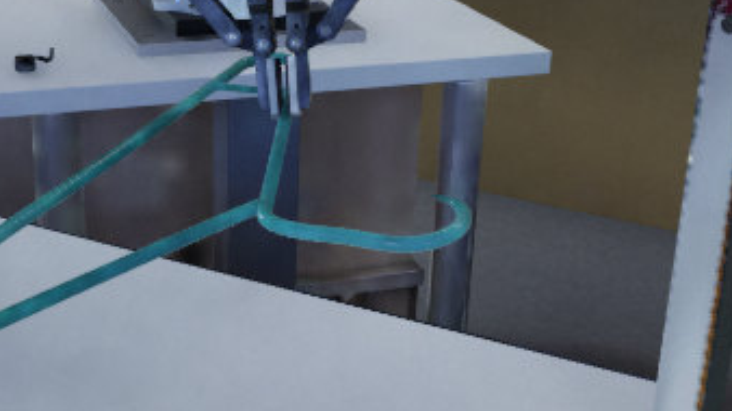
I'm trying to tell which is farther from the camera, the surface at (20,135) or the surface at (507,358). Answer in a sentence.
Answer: Between the surface at (20,135) and the surface at (507,358), the object deeper in the scene is the surface at (20,135).
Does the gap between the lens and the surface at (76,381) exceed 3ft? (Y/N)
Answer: N
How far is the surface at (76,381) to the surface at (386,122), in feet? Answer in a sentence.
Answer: The distance separating the surface at (76,381) and the surface at (386,122) is roughly 3.2ft.
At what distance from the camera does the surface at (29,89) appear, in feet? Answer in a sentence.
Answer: The z-distance from the camera to the surface at (29,89) is 4.0ft.
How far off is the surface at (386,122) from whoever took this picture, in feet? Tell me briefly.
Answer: The scene depth at the surface at (386,122) is 5.4ft.
